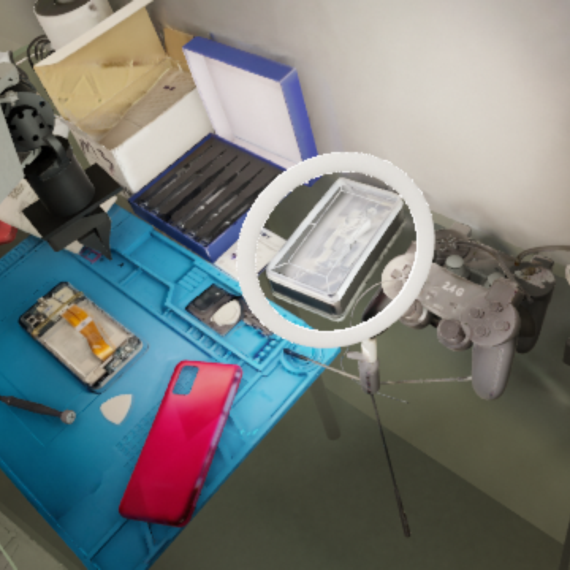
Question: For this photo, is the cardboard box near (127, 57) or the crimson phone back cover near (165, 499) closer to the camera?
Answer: crimson phone back cover

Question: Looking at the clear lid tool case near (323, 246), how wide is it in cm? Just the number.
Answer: 9.5

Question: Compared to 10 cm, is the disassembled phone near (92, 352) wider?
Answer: no

